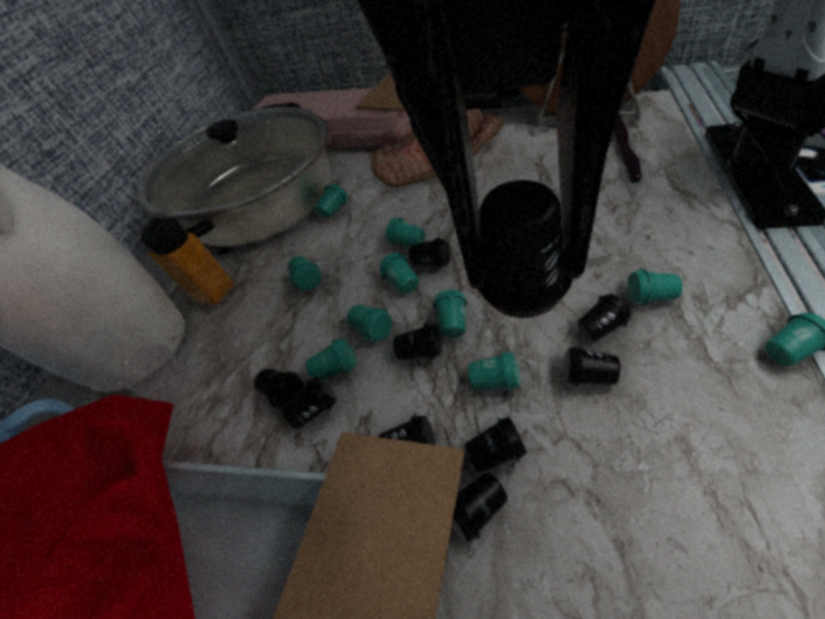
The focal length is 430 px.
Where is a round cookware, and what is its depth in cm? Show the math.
Location: (269, 143)
Endpoints: (139, 198), (323, 125)
Size in the image = √((323 - 139)² + (198 - 125)²) = 198 px
Real size ≈ 26.2 cm
Depth = focal length × real size / size in the image = 430 × 26.2 / 198 = 56.9 cm
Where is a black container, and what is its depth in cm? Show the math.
Location: (535, 272)
Endpoints: (517, 180), (526, 305)
Size in the image = √((526 - 517)² + (305 - 180)²) = 125 px
Real size ≈ 4.3 cm
Depth = focal length × real size / size in the image = 430 × 4.3 / 125 = 14.8 cm
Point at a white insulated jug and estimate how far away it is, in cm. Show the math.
Location: (58, 255)
Endpoints: (18, 356), (98, 223)
Size in the image = √((98 - 18)² + (356 - 223)²) = 155 px
Real size ≈ 13.6 cm
Depth = focal length × real size / size in the image = 430 × 13.6 / 155 = 37.7 cm
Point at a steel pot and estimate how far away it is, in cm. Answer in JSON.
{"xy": [273, 213], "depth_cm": 56.3}
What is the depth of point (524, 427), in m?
0.366
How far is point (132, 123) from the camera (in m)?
0.613
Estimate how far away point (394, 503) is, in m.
0.273
